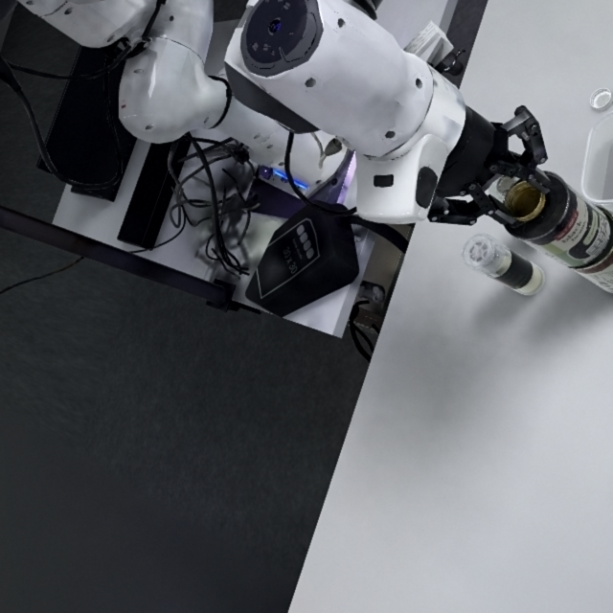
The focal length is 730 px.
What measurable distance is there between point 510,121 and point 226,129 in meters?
0.59

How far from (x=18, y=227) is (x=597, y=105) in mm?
855

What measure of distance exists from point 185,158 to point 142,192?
0.478 feet

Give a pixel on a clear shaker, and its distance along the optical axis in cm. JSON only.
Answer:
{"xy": [487, 261], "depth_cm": 87.0}

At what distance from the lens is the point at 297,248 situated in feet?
3.90

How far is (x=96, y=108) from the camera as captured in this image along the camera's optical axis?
5.590 ft

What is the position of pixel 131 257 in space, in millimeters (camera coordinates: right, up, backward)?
(-302, 85, -1255)

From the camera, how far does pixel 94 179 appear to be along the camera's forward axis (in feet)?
5.77

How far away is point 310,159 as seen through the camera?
1.22 metres

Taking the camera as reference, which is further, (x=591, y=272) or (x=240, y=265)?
(x=240, y=265)

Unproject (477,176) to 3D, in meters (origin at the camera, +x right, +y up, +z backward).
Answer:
(0.159, 0.121, -0.675)

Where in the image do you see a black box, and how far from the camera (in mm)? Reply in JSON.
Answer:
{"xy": [283, 278], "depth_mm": 1192}

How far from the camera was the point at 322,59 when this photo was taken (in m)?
0.49

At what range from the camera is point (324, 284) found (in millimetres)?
1171

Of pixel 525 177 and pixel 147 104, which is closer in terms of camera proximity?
pixel 525 177

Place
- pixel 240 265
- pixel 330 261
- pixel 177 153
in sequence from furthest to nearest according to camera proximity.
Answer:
pixel 177 153, pixel 240 265, pixel 330 261

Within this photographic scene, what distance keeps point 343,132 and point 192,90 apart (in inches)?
21.43

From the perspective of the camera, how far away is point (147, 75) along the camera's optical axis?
3.290 feet

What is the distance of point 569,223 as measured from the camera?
736 millimetres
